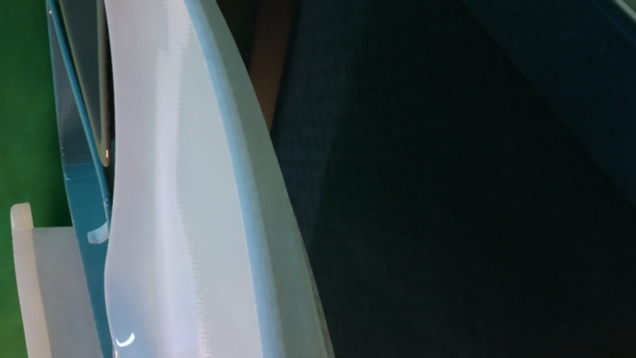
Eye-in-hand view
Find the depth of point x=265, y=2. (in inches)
13.7 in
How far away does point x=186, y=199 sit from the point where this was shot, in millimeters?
234 mm
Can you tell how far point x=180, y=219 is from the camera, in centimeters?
25.0 cm
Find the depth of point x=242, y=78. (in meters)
0.129 m
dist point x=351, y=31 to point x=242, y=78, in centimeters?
16.8 cm
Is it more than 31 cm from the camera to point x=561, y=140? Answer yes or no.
no
